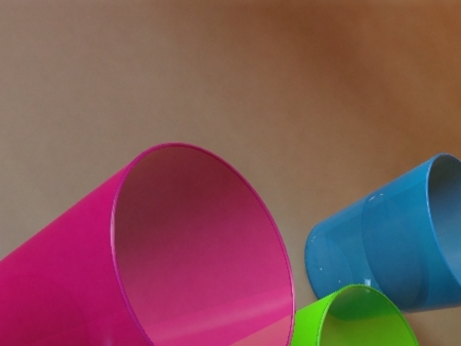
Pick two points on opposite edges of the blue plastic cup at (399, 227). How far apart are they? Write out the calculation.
Actual span ≈ 6.6 cm
Edge pixels: (393, 180), (410, 314)
Span in the image = √((410 − 393)² + (314 − 180)²) = 135 px
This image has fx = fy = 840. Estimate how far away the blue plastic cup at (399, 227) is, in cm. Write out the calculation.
Depth = focal length × actual span / span in the image = 840 × 6.6 / 135 = 41.1 cm
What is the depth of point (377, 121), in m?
0.557
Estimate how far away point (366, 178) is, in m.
0.524
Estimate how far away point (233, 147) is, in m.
0.418
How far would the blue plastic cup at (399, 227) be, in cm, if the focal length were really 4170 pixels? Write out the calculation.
Depth = focal length × actual span / span in the image = 4170 × 6.6 / 135 = 203.9 cm
